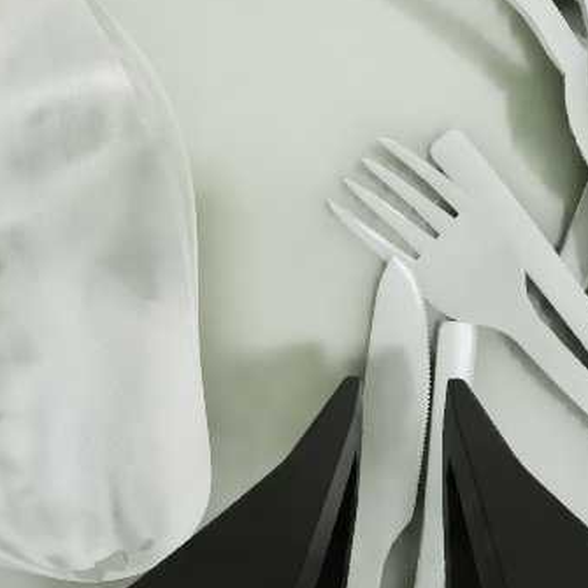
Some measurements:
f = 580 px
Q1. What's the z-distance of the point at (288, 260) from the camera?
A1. 0.145 m.

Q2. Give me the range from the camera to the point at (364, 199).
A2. 0.134 m.

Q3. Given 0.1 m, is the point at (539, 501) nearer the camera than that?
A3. Yes.

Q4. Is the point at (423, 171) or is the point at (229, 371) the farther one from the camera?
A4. The point at (229, 371).

